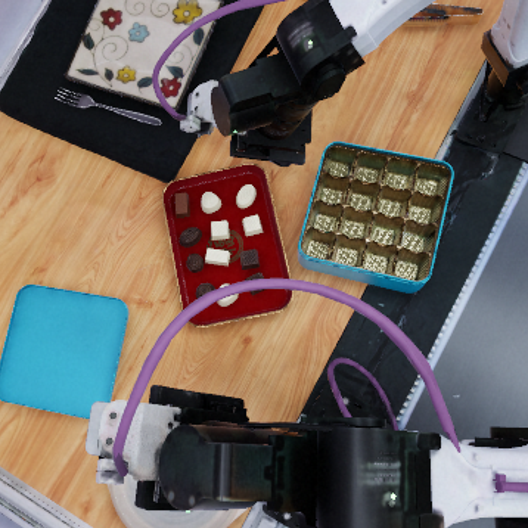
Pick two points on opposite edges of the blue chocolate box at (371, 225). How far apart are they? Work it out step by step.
Physical size ≈ 19.3 cm
Edges: (359, 281), (389, 150)
Size in the image = sqrt((389 - 359)^2 + (281 - 150)^2) = 134 px
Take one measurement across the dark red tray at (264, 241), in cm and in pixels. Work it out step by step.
Physical size ≈ 17.0 cm
Edges: (169, 246), (278, 221)
Size in the image = sqrt((278 - 169)^2 + (246 - 221)^2) = 112 px
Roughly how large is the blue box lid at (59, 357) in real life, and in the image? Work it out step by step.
Physical size ≈ 19.0 cm
Edges: (48, 411), (74, 290)
Size in the image = sqrt((74 - 48)^2 + (411 - 290)^2) = 124 px
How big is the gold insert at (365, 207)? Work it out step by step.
Physical size ≈ 17.6 cm
Edges: (314, 196), (439, 225)
Size in the image = sqrt((439 - 314)^2 + (225 - 196)^2) = 128 px
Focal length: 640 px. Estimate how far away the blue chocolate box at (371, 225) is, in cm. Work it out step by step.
Distance = focal length * physical size / size in the image = 640 * 19.3 / 134 = 92.2 cm
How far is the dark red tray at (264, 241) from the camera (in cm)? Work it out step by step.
Distance = focal length * physical size / size in the image = 640 * 17.0 / 112 = 97.1 cm
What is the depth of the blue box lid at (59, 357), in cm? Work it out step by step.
Distance = focal length * physical size / size in the image = 640 * 19.0 / 124 = 98.1 cm
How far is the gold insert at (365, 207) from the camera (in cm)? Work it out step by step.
Distance = focal length * physical size / size in the image = 640 * 17.6 / 128 = 88.0 cm
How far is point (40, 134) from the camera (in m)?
1.09
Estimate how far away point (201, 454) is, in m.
0.42
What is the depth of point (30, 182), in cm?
107.2
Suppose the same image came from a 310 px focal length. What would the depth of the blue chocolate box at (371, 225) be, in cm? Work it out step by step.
Distance = focal length * physical size / size in the image = 310 * 19.3 / 134 = 44.6 cm
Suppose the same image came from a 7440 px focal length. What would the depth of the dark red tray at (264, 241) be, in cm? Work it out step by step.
Distance = focal length * physical size / size in the image = 7440 * 17.0 / 112 = 1129.3 cm
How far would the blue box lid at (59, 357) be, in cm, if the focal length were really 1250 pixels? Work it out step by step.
Distance = focal length * physical size / size in the image = 1250 * 19.0 / 124 = 191.5 cm
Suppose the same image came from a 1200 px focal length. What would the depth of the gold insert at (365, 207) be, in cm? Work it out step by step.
Distance = focal length * physical size / size in the image = 1200 * 17.6 / 128 = 165.0 cm
